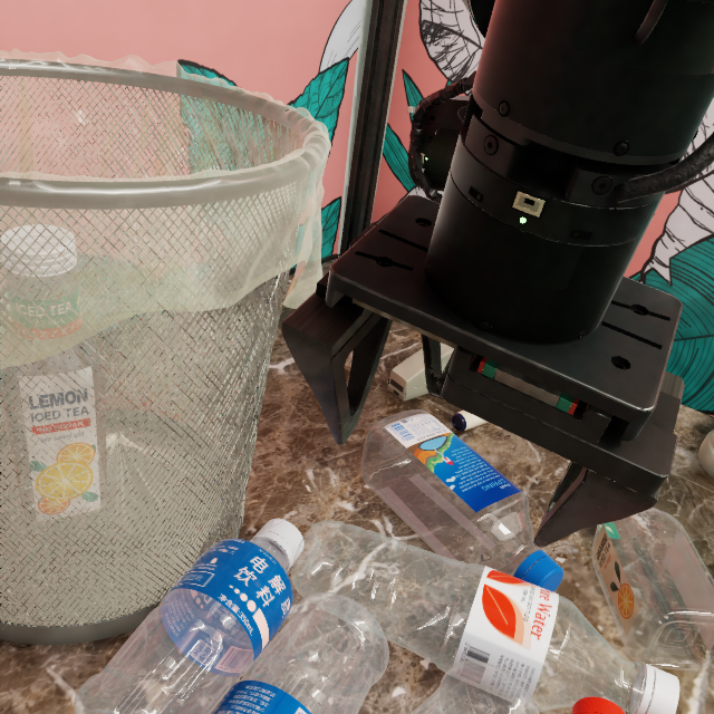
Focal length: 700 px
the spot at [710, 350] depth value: 31.3 in.
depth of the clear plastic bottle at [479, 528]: 18.6 in.
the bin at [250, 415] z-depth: 16.2 in.
